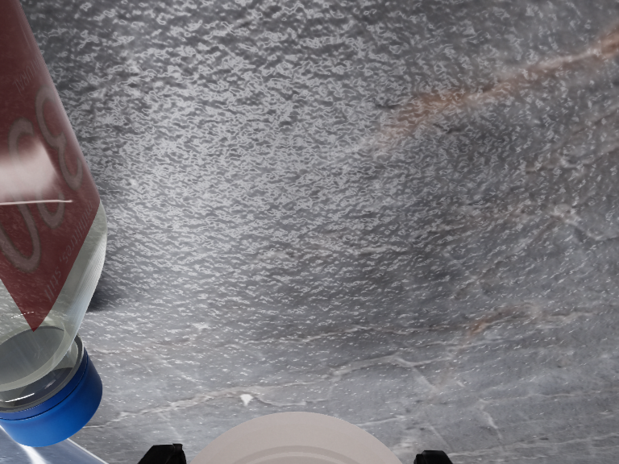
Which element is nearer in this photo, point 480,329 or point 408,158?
point 408,158

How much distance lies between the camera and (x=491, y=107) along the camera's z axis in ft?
0.49

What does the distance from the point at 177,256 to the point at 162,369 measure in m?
0.06

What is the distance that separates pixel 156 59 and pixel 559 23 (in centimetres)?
9.5

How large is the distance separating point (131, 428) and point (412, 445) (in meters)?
0.12

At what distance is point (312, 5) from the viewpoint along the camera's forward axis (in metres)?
0.14

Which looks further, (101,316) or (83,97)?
(101,316)

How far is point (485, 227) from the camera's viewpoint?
0.18m

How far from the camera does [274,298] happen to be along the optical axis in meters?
0.20

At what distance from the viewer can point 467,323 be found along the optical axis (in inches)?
8.04

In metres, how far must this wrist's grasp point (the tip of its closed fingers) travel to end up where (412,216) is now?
0.09

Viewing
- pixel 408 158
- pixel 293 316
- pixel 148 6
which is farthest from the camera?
pixel 293 316

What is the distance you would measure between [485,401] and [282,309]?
94 mm

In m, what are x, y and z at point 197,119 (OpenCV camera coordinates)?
(-0.029, -0.029, 0.155)

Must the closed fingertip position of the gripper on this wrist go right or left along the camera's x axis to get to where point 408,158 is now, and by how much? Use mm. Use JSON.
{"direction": "right", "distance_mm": 29}

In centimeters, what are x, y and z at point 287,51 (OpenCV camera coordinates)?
(-0.5, -4.3, 14.2)

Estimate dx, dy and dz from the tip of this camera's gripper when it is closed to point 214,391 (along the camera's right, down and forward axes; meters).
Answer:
(-0.035, 0.022, 0.137)

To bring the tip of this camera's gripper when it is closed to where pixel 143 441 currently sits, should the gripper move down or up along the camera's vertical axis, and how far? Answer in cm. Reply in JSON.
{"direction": "down", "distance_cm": 5.1}

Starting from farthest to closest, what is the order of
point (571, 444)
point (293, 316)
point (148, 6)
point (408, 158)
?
point (571, 444), point (293, 316), point (408, 158), point (148, 6)

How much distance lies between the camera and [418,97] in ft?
0.49

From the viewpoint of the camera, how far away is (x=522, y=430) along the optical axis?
24.7 centimetres

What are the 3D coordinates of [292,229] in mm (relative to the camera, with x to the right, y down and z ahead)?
(-5, -1, 179)

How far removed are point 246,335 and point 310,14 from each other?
118mm

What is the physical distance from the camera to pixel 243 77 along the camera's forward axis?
0.482ft

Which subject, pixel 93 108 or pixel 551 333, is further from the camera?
pixel 551 333

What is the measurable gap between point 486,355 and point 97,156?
148 millimetres

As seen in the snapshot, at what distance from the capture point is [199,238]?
182 millimetres
